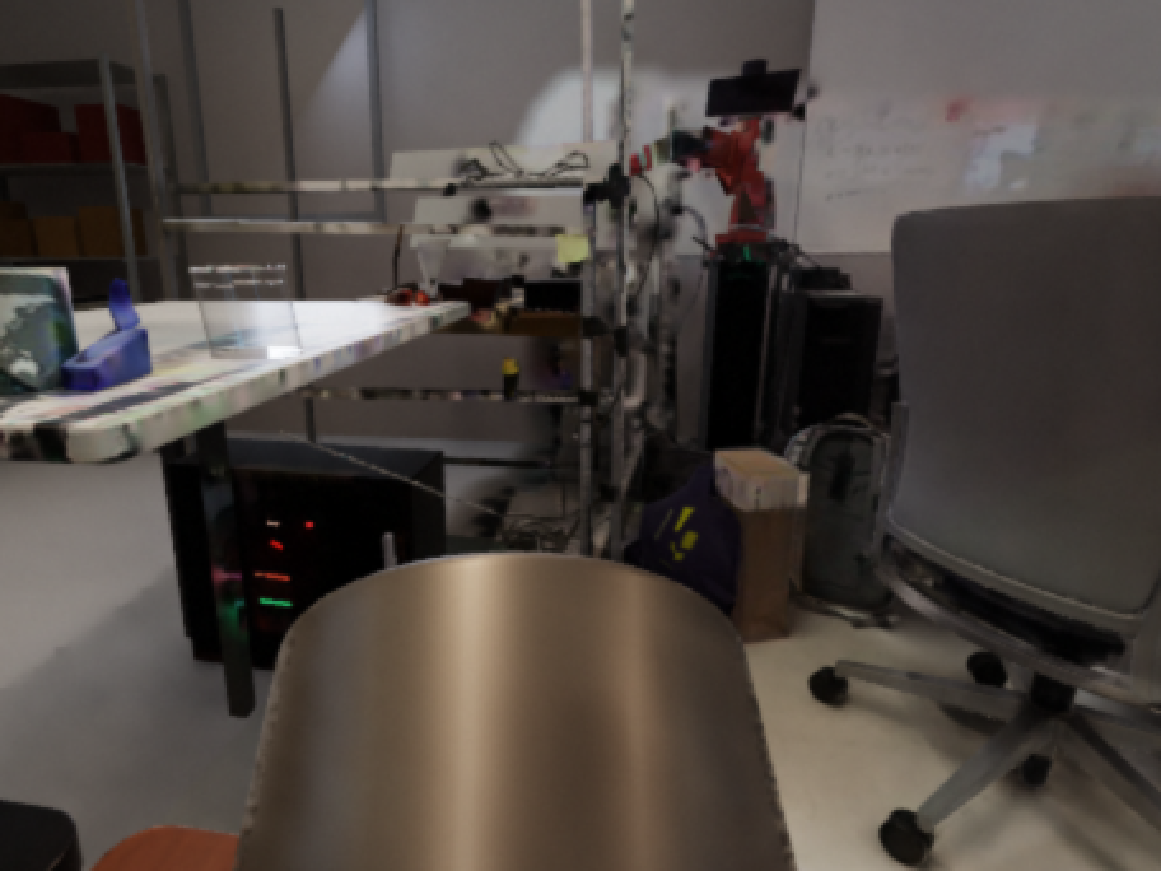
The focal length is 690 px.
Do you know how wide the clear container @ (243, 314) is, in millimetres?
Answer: ~101 mm
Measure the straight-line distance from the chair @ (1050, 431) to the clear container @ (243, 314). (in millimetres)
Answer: ~1043 mm
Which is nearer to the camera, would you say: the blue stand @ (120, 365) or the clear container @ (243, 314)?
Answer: the blue stand
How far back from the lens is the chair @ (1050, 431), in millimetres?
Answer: ~924 mm
